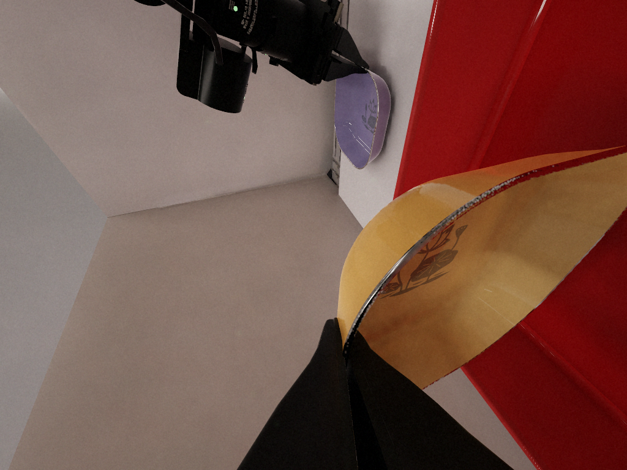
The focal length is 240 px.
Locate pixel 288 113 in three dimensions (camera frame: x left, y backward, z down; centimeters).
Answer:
(5.5, -54.1, -27.1)

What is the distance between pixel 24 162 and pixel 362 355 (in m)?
1.557

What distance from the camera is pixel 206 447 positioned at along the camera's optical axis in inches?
10.88

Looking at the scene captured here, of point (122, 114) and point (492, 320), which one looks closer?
point (492, 320)

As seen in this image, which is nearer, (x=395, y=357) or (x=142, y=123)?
(x=395, y=357)

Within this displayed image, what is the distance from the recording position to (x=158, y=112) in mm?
464

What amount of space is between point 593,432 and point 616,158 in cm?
21.1

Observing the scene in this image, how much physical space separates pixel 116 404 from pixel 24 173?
116.1 cm

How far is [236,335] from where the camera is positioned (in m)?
0.367

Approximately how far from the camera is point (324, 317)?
385mm

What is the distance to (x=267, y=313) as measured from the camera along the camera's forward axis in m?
0.391

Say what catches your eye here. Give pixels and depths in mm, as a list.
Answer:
- yellow dish [490, 232]: 141 mm
- purple dish [368, 102]: 389 mm

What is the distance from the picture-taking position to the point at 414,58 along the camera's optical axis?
28.2 cm

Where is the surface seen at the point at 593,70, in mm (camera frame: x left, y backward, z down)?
(-170, -148, -100)

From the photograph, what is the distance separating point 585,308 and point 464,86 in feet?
0.626

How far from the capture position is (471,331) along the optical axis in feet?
0.546

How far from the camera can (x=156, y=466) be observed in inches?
10.47

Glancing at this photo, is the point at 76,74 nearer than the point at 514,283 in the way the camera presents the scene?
No
